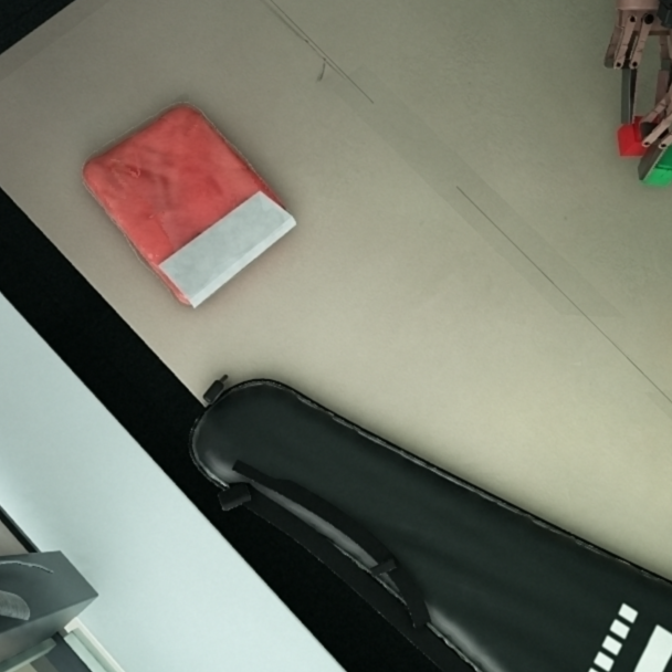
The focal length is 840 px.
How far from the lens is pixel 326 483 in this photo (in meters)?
0.87

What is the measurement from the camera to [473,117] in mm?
1016

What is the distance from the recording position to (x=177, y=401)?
1697 millimetres

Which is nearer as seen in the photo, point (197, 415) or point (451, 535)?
point (451, 535)

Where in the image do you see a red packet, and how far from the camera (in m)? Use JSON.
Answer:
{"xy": [182, 187], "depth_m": 0.930}

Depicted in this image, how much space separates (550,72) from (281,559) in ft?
3.43

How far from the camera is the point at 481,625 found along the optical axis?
0.85 metres

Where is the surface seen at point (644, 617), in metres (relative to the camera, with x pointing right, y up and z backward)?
(0.318, -0.290, -0.863)

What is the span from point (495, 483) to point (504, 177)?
362mm

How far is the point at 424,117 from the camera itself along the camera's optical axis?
3.316 feet

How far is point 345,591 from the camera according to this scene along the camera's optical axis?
1.64m

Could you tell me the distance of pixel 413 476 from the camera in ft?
2.89

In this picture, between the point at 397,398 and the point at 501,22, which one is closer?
the point at 397,398

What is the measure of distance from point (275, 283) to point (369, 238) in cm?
12.2

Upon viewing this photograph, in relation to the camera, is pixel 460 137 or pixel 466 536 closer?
pixel 466 536

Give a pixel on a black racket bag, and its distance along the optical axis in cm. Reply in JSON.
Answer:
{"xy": [550, 618], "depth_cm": 85.5}

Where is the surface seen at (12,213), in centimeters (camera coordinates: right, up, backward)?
(-67.6, 25.5, -175.8)

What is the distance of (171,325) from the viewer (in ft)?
3.04

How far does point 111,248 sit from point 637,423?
24.59 inches
